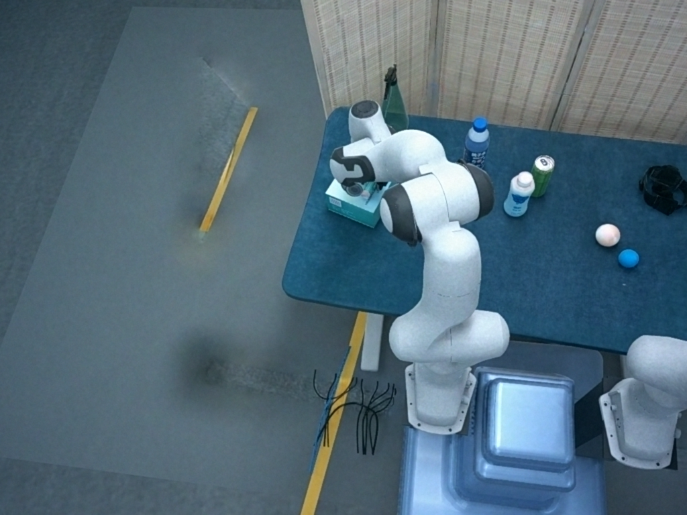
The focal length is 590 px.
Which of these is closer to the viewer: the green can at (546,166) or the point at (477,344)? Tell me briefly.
The point at (477,344), by the look of it.
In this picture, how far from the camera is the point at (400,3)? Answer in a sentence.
The point at (400,3) sits about 1.90 m away.
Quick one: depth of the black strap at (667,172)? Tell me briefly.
Estimated at 1.75 m.
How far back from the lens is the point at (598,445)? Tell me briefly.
Looks like 1.69 m.
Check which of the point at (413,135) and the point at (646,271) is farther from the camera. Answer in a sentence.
The point at (646,271) lies farther out.
